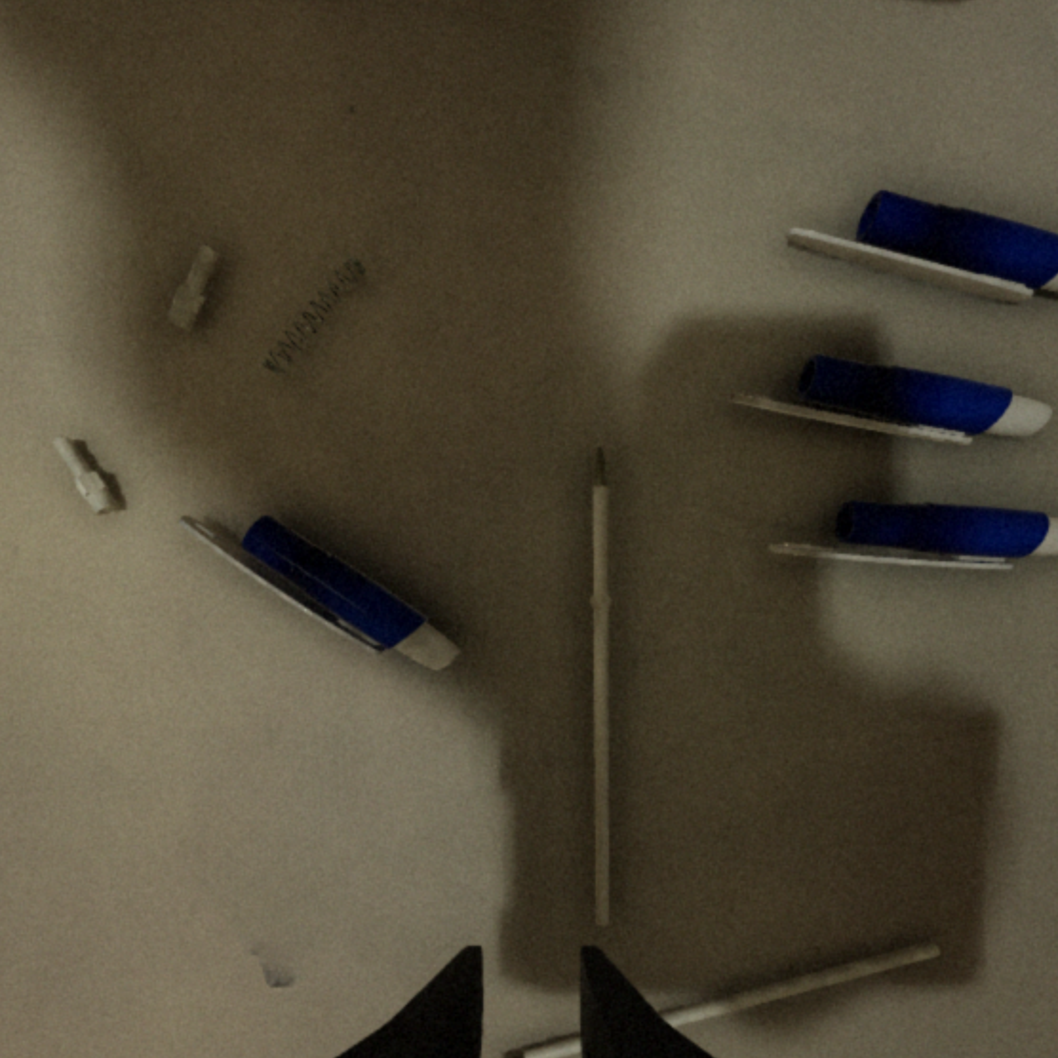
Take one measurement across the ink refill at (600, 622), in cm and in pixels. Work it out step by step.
Actual span: about 10.6 cm
Opposite edges: (600, 447), (600, 924)
Apparent span = 924 - 447 = 477 px
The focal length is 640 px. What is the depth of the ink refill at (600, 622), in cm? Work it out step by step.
Depth = focal length * actual span / apparent span = 640 * 10.6 / 477 = 14.2 cm
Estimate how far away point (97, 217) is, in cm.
13.1
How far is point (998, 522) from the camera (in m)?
0.128
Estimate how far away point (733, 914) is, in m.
0.149
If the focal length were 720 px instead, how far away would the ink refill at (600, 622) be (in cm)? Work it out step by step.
Depth = focal length * actual span / apparent span = 720 * 10.6 / 477 = 16.0 cm
